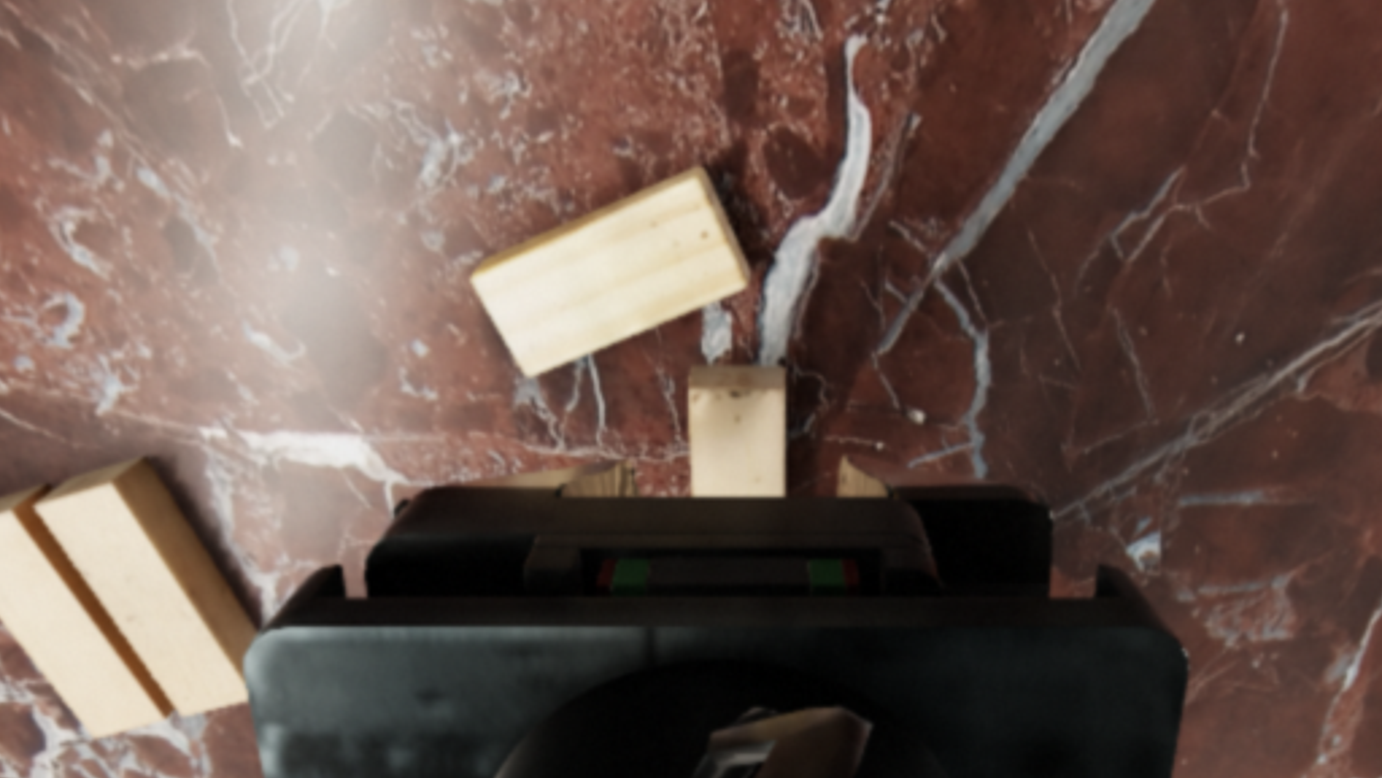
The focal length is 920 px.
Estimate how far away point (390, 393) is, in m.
0.242
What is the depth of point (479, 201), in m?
0.222
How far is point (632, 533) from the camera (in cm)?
11.4
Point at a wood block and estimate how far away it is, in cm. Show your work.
Position in the image: (738, 422)
Opposite edges: (688, 430), (784, 430)
Span in pixels = 784 - 688 = 96 px
Actual span ≈ 2.4 cm
Depth = focal length · actual span / span in pixels = 920 · 2.4 / 96 = 23.0 cm
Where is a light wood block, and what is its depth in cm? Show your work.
Position in the image: (543, 322)
Opposite edges: (496, 325), (728, 224)
Span in pixels = √((728 - 496)² + (325 - 224)²) = 253 px
Actual span ≈ 6.0 cm
Depth = focal length · actual span / span in pixels = 920 · 6.0 / 253 = 21.8 cm
